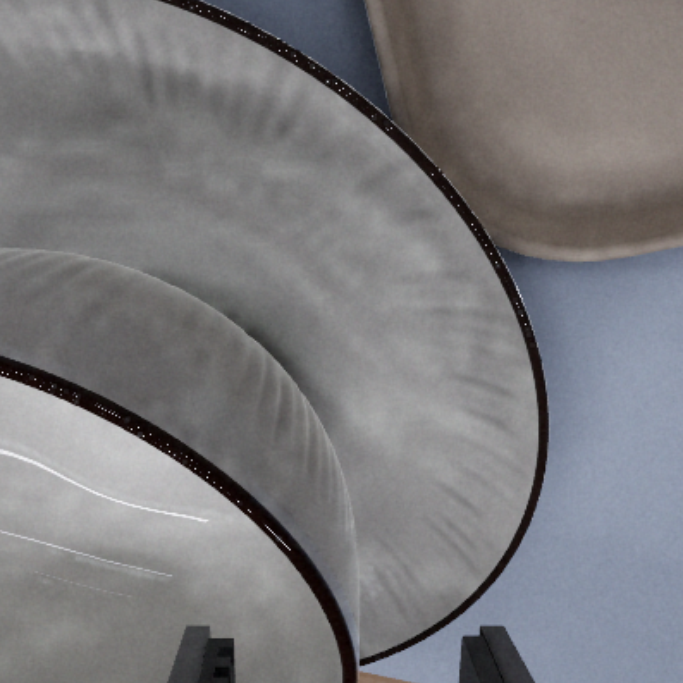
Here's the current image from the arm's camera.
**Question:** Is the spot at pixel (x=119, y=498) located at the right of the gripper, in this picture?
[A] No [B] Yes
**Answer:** [A]

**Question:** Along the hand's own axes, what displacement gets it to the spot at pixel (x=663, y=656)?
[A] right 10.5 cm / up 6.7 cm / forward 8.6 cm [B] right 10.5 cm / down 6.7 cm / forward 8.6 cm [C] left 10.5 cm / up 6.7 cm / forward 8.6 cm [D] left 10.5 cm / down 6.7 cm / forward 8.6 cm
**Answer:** [B]

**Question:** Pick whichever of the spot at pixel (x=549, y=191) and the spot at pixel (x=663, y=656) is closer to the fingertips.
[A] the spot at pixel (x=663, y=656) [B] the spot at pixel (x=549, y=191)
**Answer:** [B]

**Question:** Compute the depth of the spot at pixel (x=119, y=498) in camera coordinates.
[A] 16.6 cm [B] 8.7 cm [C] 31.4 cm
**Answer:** [A]

